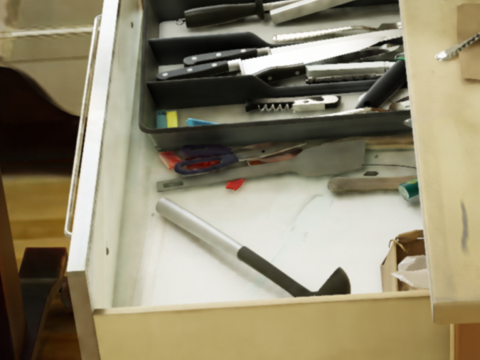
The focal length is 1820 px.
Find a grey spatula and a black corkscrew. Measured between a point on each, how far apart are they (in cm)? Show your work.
Grey spatula: at (341, 161), depth: about 226.3 cm
Black corkscrew: at (261, 104), depth: about 236.3 cm
Difference across the image: about 12.3 cm
Depth difference = 236.3 - 226.3 = 10.0 cm
Distance = sqrt(difference across the image^2 + depth difference^2) = sqrt(12.3^2 + 10.0^2) = 15.9 cm
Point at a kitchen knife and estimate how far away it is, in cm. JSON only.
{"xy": [298, 70], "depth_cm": 240.8}
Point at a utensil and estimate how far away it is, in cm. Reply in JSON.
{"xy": [171, 208], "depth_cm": 219.3}
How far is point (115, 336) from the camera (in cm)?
195.6
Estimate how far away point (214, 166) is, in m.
2.262
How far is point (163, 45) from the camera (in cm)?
246.4
